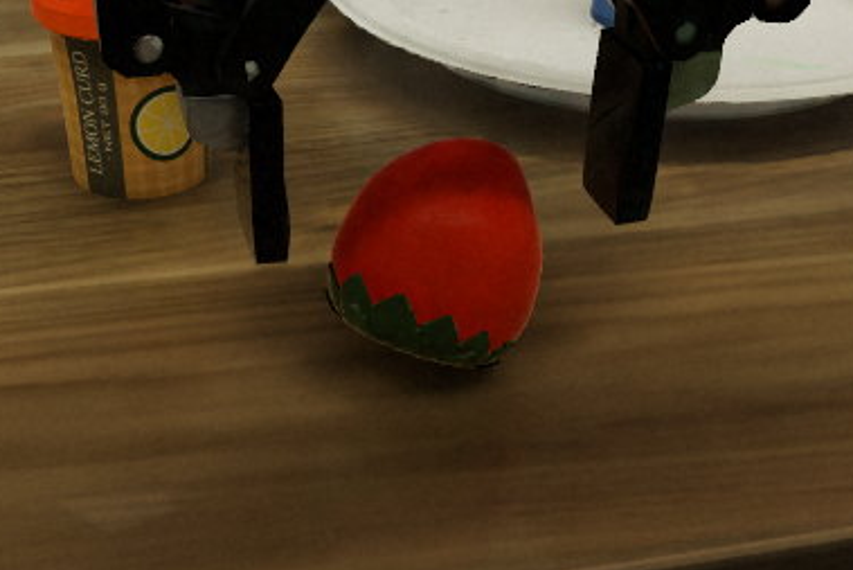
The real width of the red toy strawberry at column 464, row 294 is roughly forty-four millimetres.
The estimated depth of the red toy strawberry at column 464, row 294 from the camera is three hundred four millimetres.
